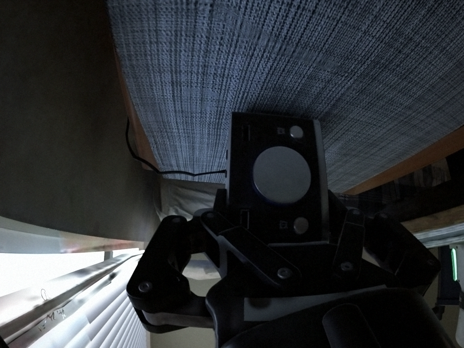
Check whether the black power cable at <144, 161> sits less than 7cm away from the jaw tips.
No

